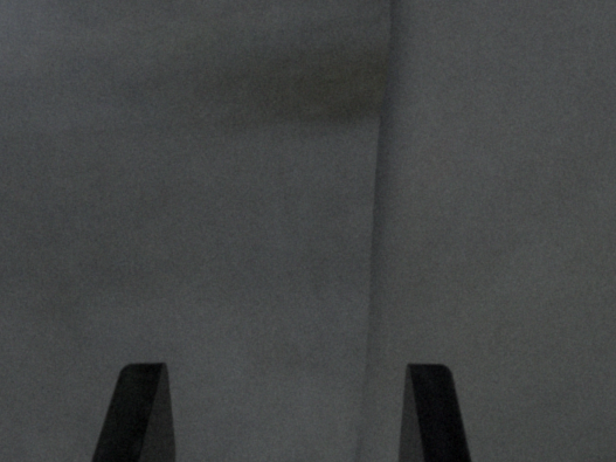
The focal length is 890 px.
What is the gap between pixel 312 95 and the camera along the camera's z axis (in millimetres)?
217

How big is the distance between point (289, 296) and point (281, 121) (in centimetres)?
5.6

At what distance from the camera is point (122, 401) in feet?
0.403

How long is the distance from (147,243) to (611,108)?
0.129m

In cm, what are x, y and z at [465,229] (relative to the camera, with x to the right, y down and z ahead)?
(4.4, 0.0, 24.8)

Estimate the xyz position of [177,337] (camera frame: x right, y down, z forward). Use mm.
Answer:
(-38, 31, 262)

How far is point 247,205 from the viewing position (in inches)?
9.39

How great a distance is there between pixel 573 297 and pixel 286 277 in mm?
83

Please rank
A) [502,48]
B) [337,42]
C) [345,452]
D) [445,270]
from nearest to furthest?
[337,42]
[502,48]
[445,270]
[345,452]

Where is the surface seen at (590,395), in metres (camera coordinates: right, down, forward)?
(0.087, 0.051, 0.274)

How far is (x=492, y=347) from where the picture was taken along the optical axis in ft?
0.872

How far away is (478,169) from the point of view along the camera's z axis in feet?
0.786

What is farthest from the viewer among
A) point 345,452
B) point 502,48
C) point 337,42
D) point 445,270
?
point 345,452

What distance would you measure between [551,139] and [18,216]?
144 mm

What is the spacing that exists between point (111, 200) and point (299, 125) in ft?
0.180

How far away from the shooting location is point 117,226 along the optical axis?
24.2cm

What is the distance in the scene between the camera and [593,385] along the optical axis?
10.71 inches

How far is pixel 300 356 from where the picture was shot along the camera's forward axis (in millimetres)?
265

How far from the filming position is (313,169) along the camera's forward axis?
232 mm

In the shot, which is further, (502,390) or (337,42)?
(502,390)

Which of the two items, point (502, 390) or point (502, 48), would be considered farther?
point (502, 390)

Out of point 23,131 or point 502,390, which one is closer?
point 23,131
